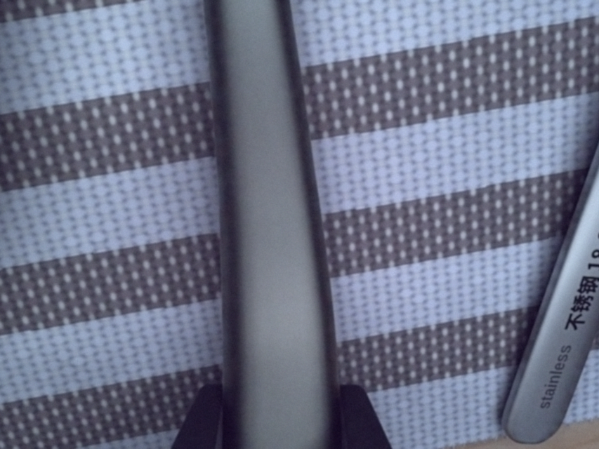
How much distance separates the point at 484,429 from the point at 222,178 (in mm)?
74

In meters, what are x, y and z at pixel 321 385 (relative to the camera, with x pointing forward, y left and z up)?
(0.095, -0.003, -0.021)

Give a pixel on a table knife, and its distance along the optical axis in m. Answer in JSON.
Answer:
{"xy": [287, 413], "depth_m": 0.095}

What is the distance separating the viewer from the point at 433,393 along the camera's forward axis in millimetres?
127

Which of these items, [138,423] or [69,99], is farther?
[138,423]

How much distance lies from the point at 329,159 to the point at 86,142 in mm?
35

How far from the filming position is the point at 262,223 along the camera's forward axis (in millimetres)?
88

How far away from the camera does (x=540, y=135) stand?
11.2 cm

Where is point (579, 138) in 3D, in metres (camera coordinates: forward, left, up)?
(0.113, -0.043, 0.013)

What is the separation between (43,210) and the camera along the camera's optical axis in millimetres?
106

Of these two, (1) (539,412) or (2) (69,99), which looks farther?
(1) (539,412)

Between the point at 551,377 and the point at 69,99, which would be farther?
the point at 551,377

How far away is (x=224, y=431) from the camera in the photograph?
9.8cm

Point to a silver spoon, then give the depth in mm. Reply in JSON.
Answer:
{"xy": [597, 245], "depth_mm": 112}

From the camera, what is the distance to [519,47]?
0.348ft

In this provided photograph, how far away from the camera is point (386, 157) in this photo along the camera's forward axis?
11.0 centimetres

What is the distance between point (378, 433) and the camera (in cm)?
9.2

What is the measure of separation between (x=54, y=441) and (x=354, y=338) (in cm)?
5.3

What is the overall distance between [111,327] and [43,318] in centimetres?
1.0
